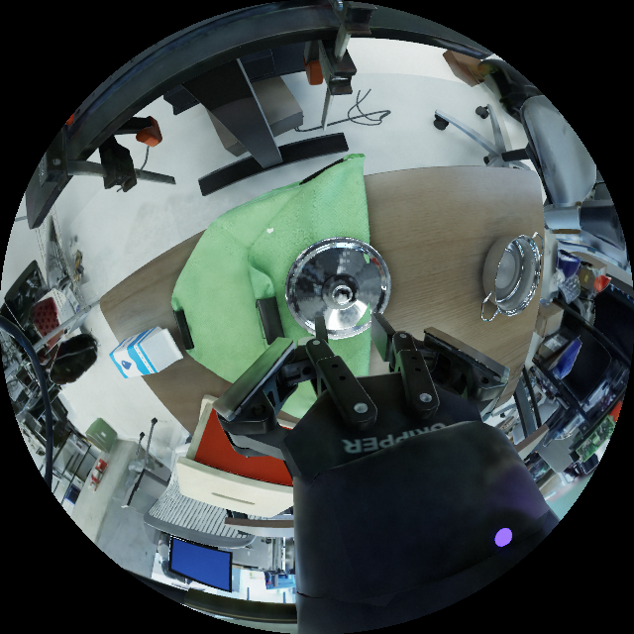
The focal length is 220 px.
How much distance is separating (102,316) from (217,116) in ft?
4.69

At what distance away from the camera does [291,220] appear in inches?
6.71

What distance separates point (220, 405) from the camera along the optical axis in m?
0.07

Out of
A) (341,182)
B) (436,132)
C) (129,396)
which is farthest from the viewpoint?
(129,396)

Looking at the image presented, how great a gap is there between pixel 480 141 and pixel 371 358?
1057mm

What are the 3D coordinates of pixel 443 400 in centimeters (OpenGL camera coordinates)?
(5.3, -3.5, -7.7)

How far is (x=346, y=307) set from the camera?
0.20m

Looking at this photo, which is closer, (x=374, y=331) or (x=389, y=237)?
(x=374, y=331)

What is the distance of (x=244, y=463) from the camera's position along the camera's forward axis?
0.20 metres

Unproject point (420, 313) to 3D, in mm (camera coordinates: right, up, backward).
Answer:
(112, 4, -220)

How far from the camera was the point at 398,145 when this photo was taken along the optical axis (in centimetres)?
68.2

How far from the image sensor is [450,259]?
19.4 cm

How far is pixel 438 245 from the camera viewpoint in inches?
7.39

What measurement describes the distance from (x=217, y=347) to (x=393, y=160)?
0.95 metres

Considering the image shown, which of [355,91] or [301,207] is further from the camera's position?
[355,91]

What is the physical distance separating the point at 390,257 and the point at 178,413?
366 millimetres

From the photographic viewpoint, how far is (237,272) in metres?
0.19
